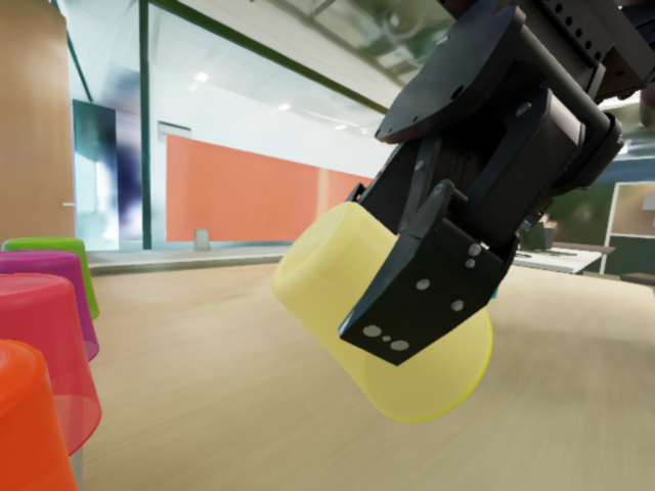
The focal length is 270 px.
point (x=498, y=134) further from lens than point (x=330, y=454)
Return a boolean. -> false
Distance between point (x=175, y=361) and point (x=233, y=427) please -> They're about 13.8 cm apart.
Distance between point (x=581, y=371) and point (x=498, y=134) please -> About 42.9 cm apart.
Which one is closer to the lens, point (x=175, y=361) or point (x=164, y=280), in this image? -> Pretty sure it's point (x=175, y=361).
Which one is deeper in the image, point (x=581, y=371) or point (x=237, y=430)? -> That would be point (x=581, y=371).
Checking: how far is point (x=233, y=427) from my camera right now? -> It's about 23.2 cm away.
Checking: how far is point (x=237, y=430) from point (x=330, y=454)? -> The distance is about 8.0 cm.
